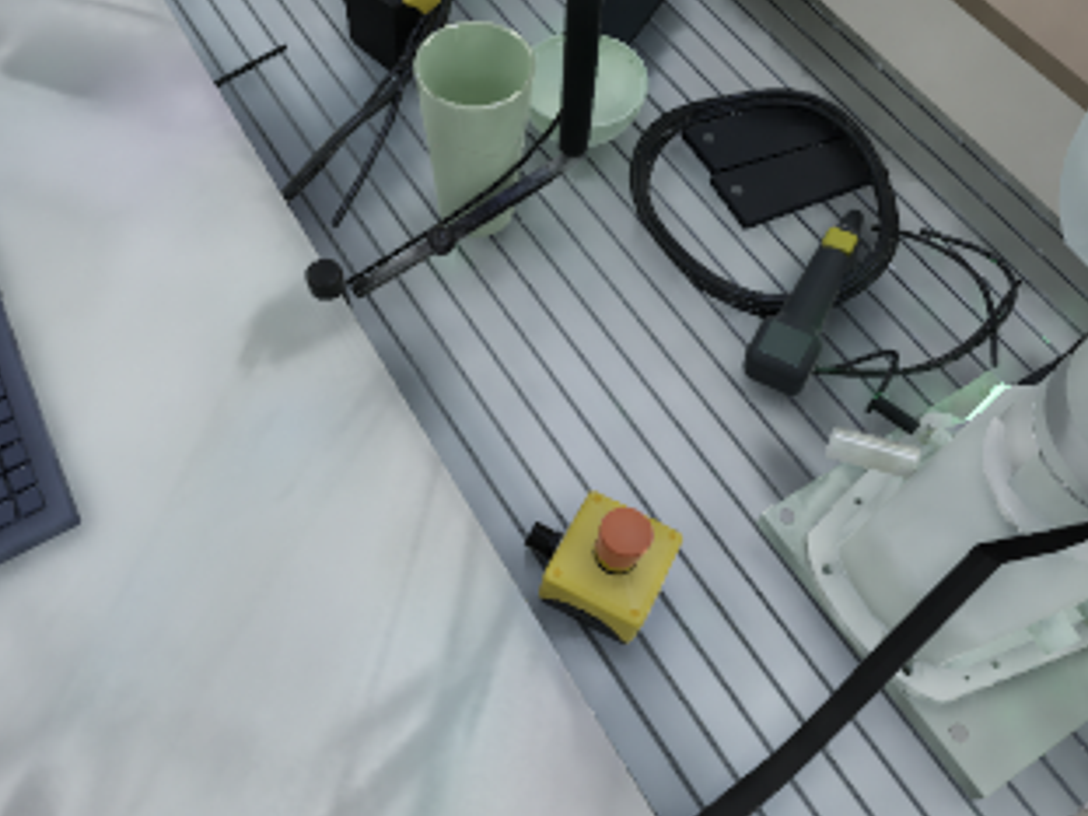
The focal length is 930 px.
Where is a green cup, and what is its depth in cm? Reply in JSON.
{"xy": [488, 78], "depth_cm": 72.7}
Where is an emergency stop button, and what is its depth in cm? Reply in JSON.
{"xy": [620, 579], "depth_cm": 60.4}
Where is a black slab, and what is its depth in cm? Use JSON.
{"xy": [837, 166], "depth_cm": 81.6}
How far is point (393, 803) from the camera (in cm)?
54.8
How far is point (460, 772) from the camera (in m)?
0.55
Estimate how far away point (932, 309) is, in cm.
76.3
